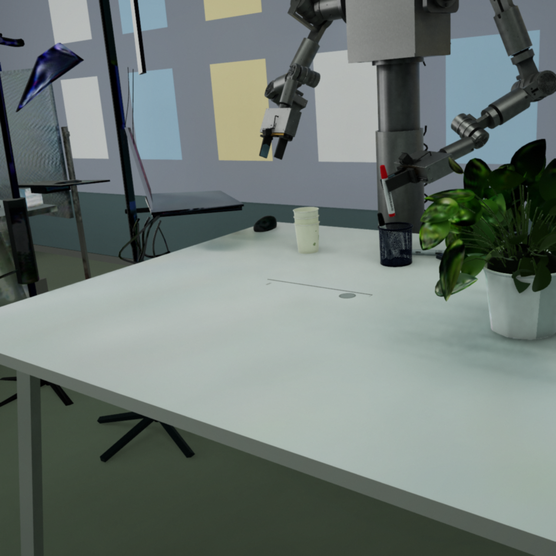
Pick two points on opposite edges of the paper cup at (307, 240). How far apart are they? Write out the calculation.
True size ~ 8.4 cm
Opposite edges: (306, 225), (308, 253)
Size in the image = sqrt((308 - 306)**2 + (253 - 225)**2) = 28 px
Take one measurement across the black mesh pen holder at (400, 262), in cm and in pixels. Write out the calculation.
True size ~ 8.9 cm
Opposite edges: (379, 244), (412, 244)
Size in the image = 412 - 379 = 33 px
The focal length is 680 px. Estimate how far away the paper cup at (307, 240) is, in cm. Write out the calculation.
Distance = focal length * true size / size in the image = 680 * 8.4 / 28 = 204.0 cm
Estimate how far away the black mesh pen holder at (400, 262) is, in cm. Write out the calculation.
Distance = focal length * true size / size in the image = 680 * 8.9 / 33 = 183.4 cm
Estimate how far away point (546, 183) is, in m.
1.226
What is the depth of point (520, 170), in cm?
122.8
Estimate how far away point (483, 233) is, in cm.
122.3
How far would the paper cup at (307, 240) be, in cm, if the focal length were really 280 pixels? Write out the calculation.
Distance = focal length * true size / size in the image = 280 * 8.4 / 28 = 84.0 cm
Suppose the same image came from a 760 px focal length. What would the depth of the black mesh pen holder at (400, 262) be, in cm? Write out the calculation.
Distance = focal length * true size / size in the image = 760 * 8.9 / 33 = 205.0 cm
